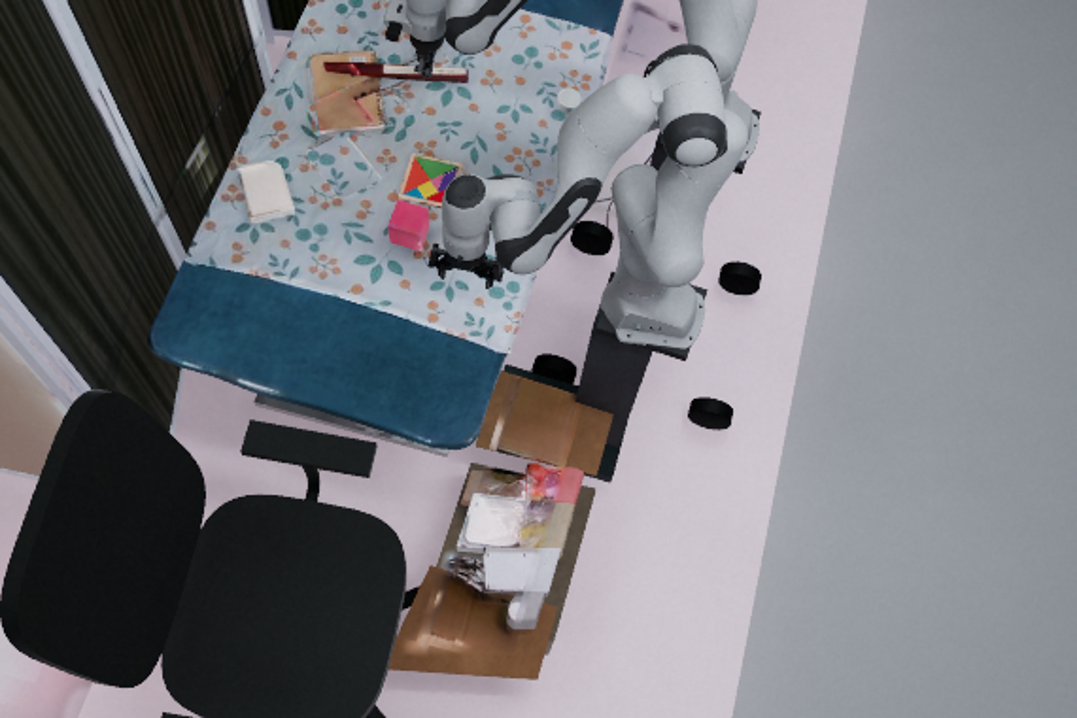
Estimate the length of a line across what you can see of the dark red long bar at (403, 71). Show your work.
True size ≈ 33.0 cm
Endpoints: (323, 67), (468, 76)
Size in the image = √((468 - 323)² + (76 - 67)²) = 145 px
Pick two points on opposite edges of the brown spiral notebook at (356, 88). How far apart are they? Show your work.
True size ≈ 15.4 cm
Endpoints: (313, 95), (381, 85)
Size in the image = √((381 - 313)² + (95 - 85)²) = 69 px
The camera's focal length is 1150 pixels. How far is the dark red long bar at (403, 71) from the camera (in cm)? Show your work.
Distance from the camera = focal length × true size / size in the image = 1150 × 33.0 / 145 = 261.7 cm
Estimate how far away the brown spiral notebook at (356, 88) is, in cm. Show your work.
Distance from the camera = focal length × true size / size in the image = 1150 × 15.4 / 69 = 256.7 cm
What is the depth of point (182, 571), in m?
2.304
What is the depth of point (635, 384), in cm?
267.3
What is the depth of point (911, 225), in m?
3.508
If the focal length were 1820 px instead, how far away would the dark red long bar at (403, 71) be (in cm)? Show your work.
Distance from the camera = focal length × true size / size in the image = 1820 × 33.0 / 145 = 414.2 cm
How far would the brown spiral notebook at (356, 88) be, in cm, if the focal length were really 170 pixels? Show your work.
Distance from the camera = focal length × true size / size in the image = 170 × 15.4 / 69 = 37.9 cm
